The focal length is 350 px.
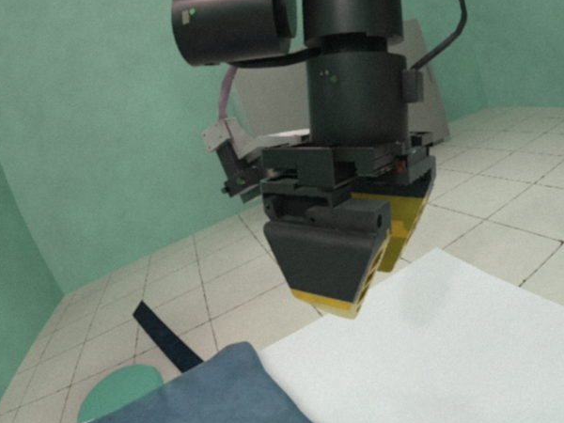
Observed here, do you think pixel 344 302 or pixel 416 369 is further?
pixel 416 369

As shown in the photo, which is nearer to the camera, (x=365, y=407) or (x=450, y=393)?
(x=450, y=393)

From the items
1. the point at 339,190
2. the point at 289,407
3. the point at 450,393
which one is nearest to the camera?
the point at 339,190

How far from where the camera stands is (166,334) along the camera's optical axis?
120.8cm

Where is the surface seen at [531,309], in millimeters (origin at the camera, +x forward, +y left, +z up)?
(302, -267, -112)

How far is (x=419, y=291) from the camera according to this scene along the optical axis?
1.397ft

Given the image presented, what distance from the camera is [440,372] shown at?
295mm

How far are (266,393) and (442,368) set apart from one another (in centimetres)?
18.9

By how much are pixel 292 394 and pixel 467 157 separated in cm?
174.9

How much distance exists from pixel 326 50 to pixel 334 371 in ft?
1.076

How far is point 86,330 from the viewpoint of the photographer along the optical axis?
1520 millimetres

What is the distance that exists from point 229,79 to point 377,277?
93.0 cm

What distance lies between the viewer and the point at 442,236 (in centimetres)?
111.1

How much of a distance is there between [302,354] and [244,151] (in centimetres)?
29.1

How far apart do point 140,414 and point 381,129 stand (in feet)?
1.438

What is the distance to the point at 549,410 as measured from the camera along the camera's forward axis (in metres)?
0.195

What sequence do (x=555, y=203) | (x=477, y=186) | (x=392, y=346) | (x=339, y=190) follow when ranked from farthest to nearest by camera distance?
(x=477, y=186), (x=555, y=203), (x=392, y=346), (x=339, y=190)

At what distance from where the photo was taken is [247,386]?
0.372 m

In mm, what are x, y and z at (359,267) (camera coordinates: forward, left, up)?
(149, -34, -25)

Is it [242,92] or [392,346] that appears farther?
[242,92]

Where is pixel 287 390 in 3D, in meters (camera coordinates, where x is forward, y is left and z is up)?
(0.362, 0.000, -0.202)

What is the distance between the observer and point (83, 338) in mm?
1442

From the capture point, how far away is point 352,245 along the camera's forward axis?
0.148 m
